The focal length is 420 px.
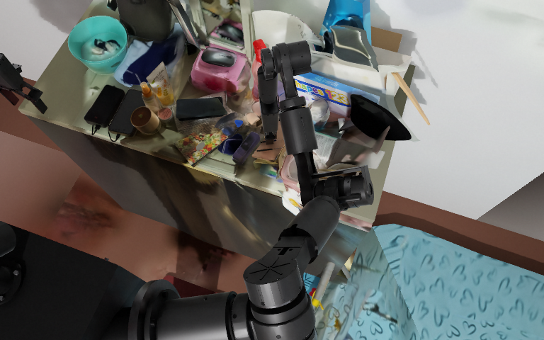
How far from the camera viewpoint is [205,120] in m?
1.346

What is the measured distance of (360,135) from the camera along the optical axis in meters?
1.159

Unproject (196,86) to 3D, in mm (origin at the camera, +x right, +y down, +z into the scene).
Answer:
(-252, -280, 1418)

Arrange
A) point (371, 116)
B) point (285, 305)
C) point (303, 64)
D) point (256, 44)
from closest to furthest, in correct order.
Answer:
1. point (285, 305)
2. point (303, 64)
3. point (371, 116)
4. point (256, 44)

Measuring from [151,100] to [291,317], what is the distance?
2.975 feet

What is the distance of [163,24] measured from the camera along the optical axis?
1.447 metres

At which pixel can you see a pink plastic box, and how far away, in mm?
[205, 78], 1383 mm

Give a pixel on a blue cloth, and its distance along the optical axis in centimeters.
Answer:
(138, 50), 144.4 centimeters

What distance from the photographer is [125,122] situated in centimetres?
135.8

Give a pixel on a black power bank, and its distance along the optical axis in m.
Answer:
[101, 115], 1.355 m

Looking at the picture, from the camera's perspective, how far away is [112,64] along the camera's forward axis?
1.393 metres

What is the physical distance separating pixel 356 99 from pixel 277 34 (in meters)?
0.364

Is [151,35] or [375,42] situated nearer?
[375,42]

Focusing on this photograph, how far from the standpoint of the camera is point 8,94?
47.20 inches

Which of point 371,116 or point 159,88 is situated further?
point 159,88

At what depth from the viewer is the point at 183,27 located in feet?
4.677

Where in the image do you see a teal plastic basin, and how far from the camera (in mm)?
[77,40], 1420 mm

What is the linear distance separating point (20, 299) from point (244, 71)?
3.113 ft

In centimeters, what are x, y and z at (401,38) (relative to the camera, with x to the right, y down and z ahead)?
(41.0, -41.7, 134.7)

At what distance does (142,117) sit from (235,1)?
44.3cm

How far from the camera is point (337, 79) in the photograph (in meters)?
1.174

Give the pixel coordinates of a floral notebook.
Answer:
[204,147]
